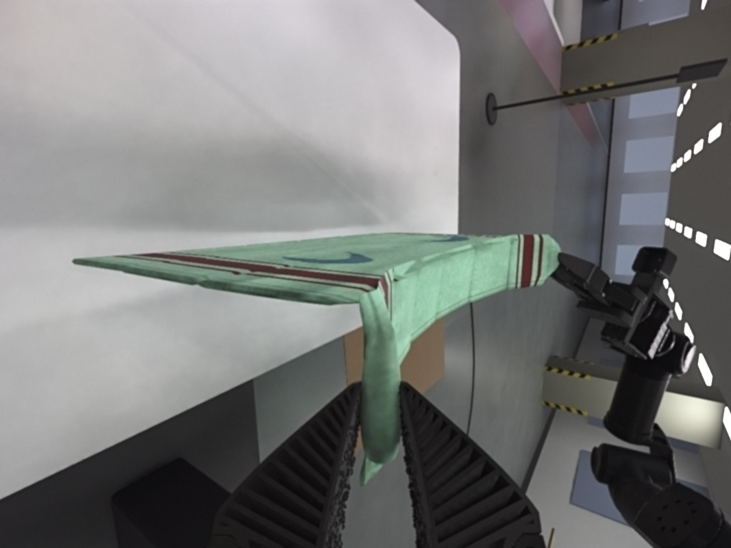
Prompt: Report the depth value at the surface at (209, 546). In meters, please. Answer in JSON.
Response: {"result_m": 0.079}

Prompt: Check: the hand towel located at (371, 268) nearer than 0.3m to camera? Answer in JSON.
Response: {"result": true}

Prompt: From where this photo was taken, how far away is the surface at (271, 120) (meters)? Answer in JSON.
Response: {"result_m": 0.454}

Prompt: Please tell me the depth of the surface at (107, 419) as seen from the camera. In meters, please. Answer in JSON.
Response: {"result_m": 0.343}

